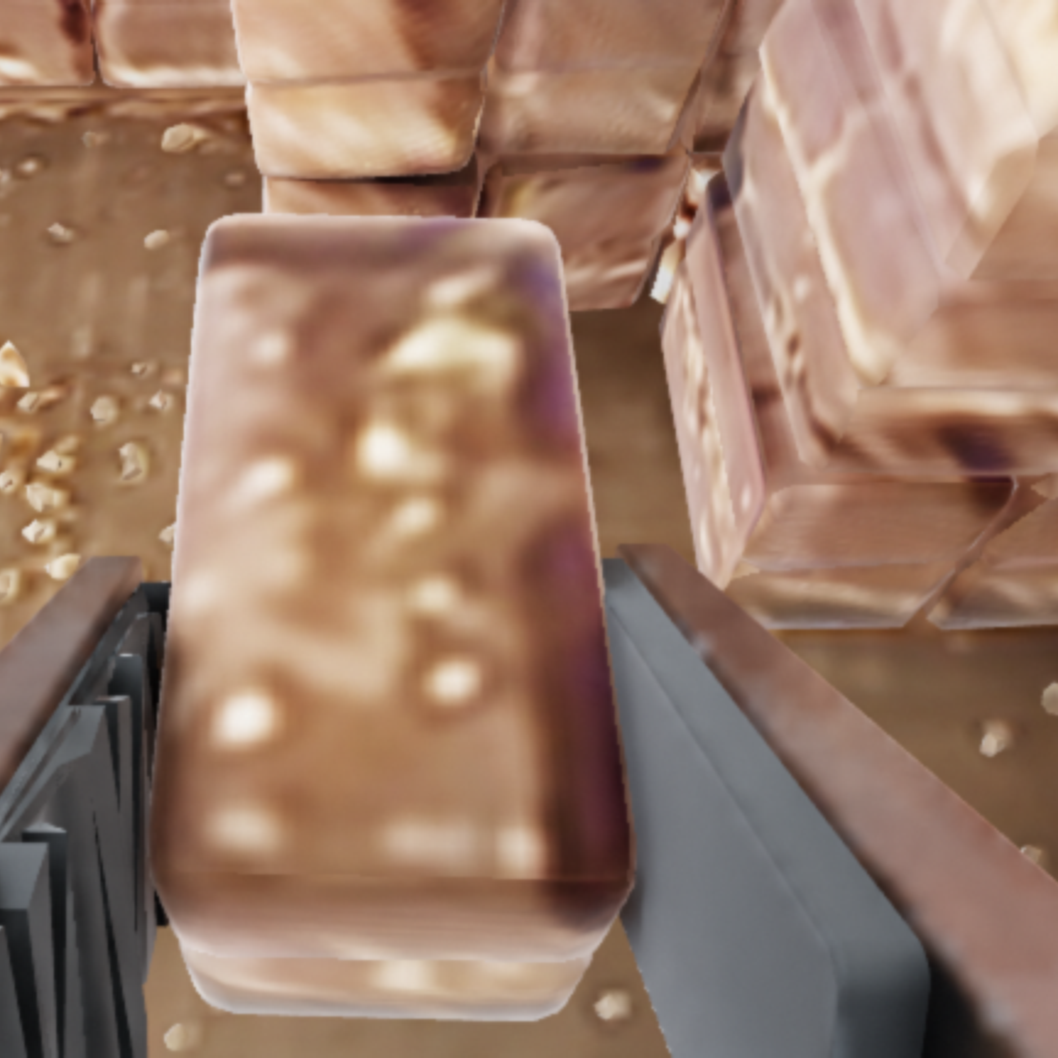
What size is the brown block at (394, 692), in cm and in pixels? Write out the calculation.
Real size ≈ 6.0 cm
Endpoints: (388, 1018), (405, 215)
Size in pixels = sqrt((405 - 388)^2 + (1018 - 215)^2) = 803 px
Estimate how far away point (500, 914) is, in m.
0.067
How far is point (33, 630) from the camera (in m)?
0.069
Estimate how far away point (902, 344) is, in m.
0.114
